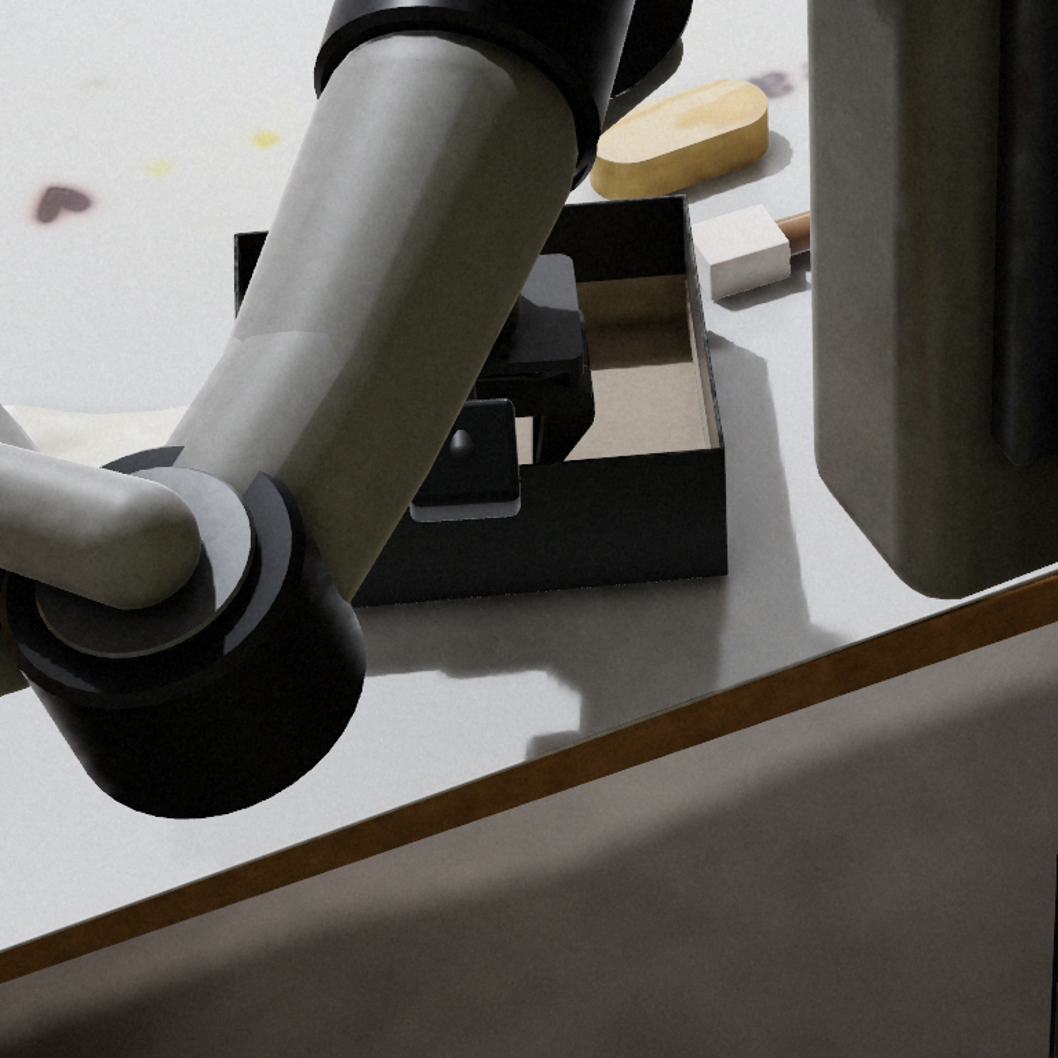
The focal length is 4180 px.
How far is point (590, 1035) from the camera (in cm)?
248.6
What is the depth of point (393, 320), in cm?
117.2
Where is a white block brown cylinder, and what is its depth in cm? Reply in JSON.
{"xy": [725, 244], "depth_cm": 181.9}
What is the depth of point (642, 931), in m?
2.544
